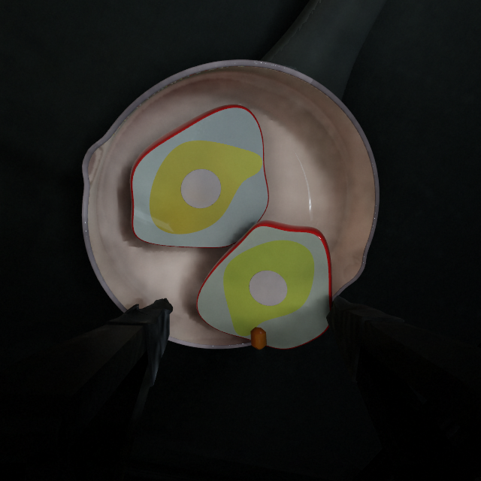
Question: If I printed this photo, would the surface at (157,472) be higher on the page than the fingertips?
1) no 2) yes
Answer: 1) no

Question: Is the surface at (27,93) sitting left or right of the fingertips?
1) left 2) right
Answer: 1) left

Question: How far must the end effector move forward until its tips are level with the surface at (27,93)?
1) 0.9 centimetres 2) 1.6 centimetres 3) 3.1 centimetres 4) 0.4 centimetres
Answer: 3) 3.1 centimetres

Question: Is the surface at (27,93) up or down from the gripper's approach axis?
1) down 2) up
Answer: 2) up

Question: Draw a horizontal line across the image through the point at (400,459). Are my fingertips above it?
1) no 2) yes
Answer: 2) yes

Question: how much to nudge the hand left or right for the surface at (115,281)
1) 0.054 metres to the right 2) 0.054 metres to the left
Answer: 2) 0.054 metres to the left

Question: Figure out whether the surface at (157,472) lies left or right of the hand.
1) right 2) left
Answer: 2) left

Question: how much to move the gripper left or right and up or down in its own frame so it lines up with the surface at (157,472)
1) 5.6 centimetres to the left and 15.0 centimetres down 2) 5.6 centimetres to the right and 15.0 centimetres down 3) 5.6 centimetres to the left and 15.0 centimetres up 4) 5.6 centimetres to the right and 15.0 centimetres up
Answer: 1) 5.6 centimetres to the left and 15.0 centimetres down

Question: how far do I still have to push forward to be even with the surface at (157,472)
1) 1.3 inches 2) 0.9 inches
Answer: 1) 1.3 inches

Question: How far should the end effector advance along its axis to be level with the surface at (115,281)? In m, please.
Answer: 0.010 metres

